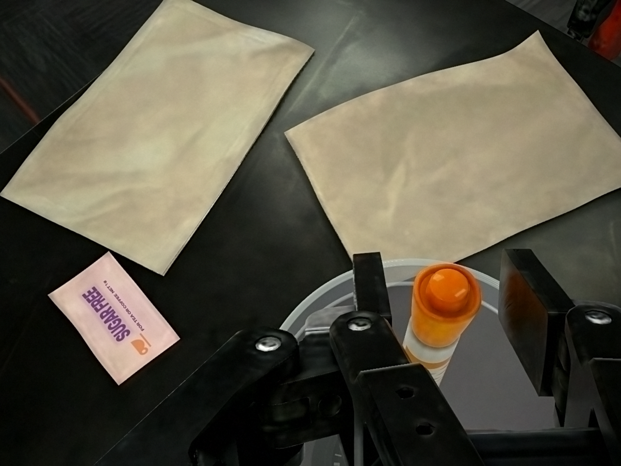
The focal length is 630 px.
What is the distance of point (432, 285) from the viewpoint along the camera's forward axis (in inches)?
6.75

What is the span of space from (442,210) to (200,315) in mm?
133

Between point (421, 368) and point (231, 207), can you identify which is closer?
point (421, 368)

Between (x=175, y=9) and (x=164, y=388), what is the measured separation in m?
0.236

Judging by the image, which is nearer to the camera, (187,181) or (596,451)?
(596,451)

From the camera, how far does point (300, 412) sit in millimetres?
124

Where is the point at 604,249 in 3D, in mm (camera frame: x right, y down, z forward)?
(146, 8, 311)

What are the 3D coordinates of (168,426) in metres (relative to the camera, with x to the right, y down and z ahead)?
(-0.022, 0.030, 0.098)

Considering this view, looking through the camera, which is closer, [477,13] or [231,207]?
[231,207]

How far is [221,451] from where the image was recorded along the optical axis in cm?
10.2

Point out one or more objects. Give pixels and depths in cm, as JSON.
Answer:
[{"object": "tan paper", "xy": [497, 145], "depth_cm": 33.9}, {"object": "pink packet", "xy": [109, 332], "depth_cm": 29.6}]

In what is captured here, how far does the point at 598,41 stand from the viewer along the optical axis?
1.935 ft

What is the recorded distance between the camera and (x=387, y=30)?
38.4cm

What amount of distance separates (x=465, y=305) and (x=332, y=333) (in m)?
0.063

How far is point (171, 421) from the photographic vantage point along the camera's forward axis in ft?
0.326

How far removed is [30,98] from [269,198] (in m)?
1.566

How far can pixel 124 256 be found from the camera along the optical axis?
315mm

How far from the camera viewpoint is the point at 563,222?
319mm
